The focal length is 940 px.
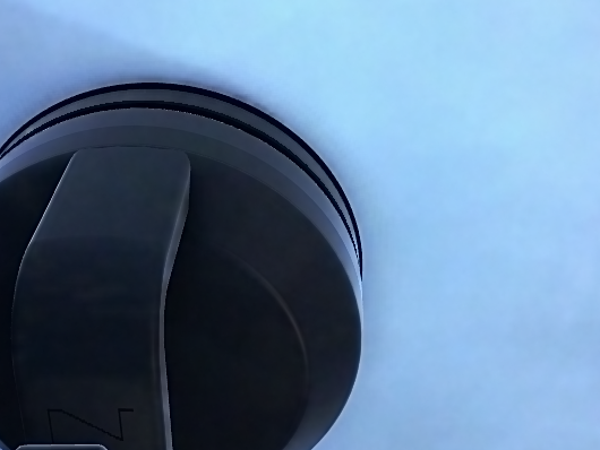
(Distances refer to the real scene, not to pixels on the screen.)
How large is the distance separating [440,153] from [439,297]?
0.111 ft

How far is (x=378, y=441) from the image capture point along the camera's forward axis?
0.22m

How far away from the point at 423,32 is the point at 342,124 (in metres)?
0.02

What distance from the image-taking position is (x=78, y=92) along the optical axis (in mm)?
179

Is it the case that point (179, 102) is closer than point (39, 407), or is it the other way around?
point (39, 407)

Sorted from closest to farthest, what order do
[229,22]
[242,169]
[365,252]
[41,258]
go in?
[41,258] → [242,169] → [229,22] → [365,252]

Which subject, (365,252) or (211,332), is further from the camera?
(365,252)

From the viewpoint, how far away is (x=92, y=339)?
0.12 metres

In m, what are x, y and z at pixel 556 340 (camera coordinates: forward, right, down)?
(0.204, 0.056, 0.025)

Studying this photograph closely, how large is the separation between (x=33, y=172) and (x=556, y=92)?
9.6 centimetres

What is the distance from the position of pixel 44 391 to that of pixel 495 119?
10.0 cm

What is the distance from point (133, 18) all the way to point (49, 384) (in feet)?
0.25

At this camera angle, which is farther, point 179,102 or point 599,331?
point 599,331

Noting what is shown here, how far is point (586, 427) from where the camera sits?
21.6 centimetres

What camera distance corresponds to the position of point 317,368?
159mm

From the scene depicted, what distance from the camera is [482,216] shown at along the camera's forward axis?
190 millimetres

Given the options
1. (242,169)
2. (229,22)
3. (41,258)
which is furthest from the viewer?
(229,22)

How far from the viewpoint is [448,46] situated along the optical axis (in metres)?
0.17

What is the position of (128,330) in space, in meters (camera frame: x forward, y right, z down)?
(0.119, -0.022, 0.013)

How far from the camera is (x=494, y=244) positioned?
7.61 inches

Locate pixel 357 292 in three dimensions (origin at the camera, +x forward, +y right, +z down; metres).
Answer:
(0.164, 0.010, 0.012)

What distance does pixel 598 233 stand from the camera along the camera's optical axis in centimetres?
19.1

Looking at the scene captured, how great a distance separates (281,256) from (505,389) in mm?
84
